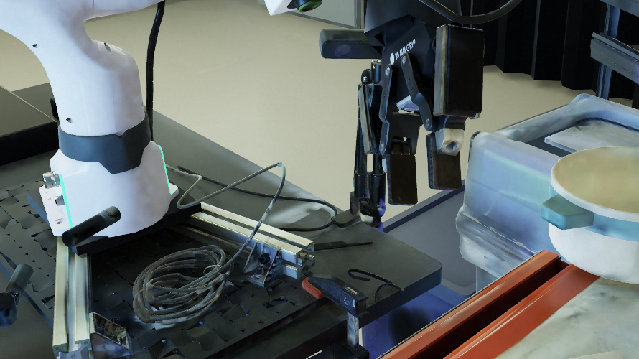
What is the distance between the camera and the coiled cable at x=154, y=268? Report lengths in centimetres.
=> 98.9 cm.
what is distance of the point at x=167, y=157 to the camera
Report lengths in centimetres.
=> 138.7 cm.
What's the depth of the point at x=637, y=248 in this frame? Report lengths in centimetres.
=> 53.6 cm.
